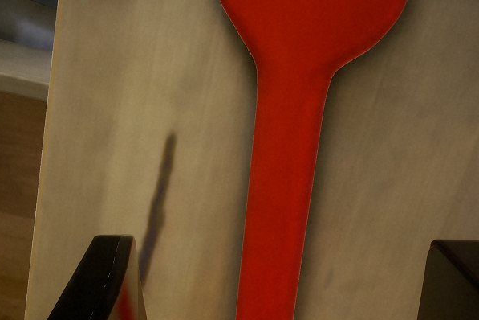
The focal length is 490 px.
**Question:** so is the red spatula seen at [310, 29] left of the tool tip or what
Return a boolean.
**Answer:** False

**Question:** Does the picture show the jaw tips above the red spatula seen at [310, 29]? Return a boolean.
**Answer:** False.

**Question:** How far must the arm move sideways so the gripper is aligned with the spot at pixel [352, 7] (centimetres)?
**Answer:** Right by 2.7cm.

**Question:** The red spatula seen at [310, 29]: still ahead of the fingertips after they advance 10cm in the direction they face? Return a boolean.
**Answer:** False

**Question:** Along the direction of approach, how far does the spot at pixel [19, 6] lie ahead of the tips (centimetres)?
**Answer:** About 28.0cm.

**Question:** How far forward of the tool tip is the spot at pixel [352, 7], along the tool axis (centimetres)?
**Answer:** About 7.8cm.

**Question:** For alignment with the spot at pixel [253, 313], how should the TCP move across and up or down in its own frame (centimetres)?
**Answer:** Right by 0.1cm; down by 6.0cm.

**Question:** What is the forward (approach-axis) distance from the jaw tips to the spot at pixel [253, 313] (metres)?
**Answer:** About 0.077m.

